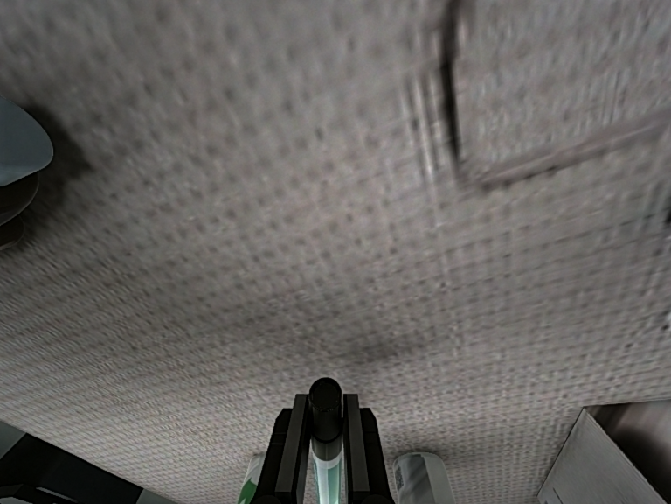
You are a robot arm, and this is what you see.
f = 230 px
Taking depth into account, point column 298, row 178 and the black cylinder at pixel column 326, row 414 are 92 millimetres apart.
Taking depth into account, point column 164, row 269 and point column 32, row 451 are 491 millimetres apart.
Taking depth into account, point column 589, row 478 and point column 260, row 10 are 345 millimetres apart.
